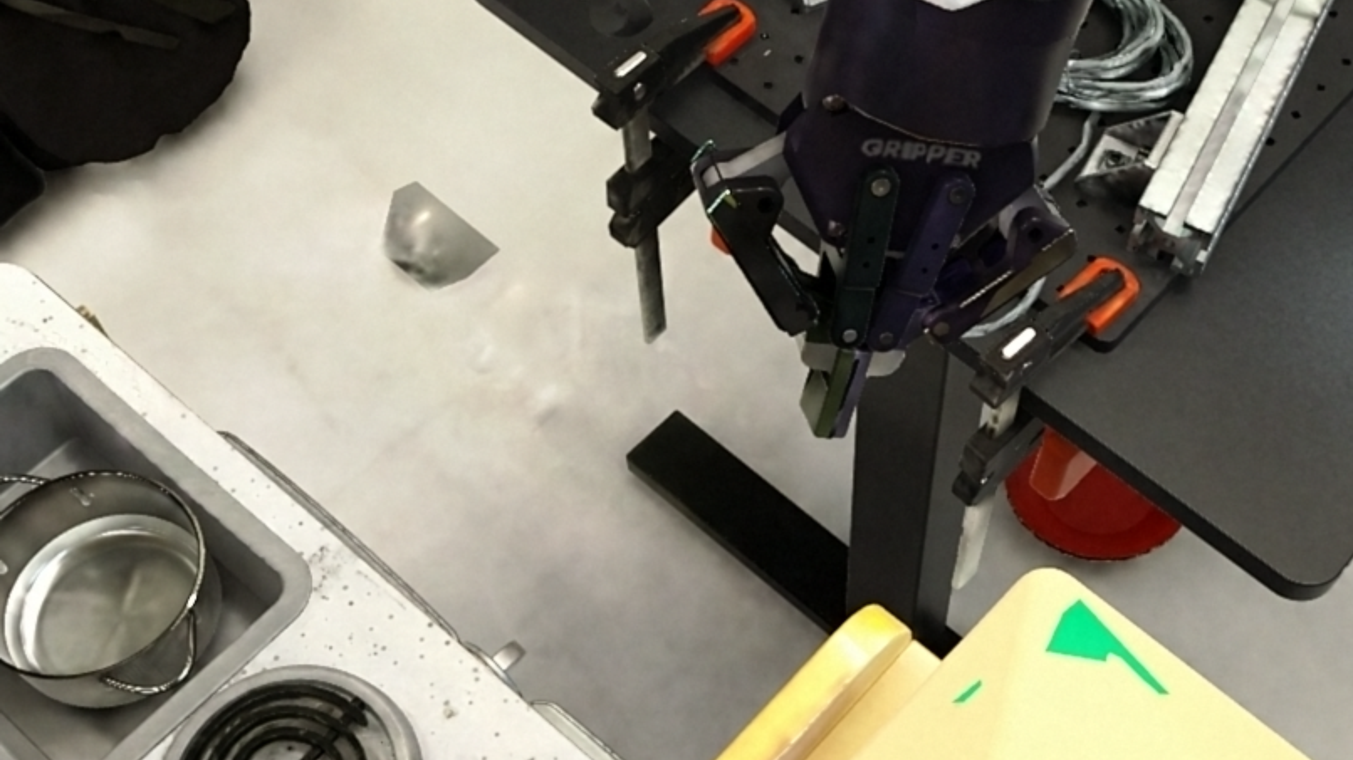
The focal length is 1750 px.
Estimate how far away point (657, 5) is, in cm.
99.7
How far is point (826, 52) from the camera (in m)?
0.508
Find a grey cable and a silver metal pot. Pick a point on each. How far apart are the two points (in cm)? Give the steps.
Grey cable: at (1123, 2), depth ≈ 96.6 cm
Silver metal pot: at (91, 609), depth ≈ 102.0 cm
Difference across the image ≈ 68.4 cm
Depth difference = 102.0 − 96.6 = 5.4 cm
Total distance = √(difference across the image² + depth difference²) = √(68.4² + 5.4²) = 68.6 cm
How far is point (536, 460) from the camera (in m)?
1.651
